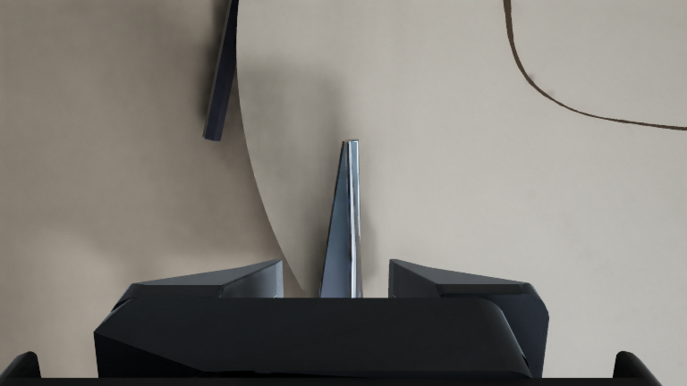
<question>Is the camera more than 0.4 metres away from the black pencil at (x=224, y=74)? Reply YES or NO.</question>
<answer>NO</answer>
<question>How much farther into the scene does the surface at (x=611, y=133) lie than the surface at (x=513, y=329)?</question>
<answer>0.08 metres</answer>
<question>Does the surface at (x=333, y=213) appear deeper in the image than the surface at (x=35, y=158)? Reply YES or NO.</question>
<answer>NO</answer>
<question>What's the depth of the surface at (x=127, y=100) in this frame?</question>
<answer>0.22 metres</answer>
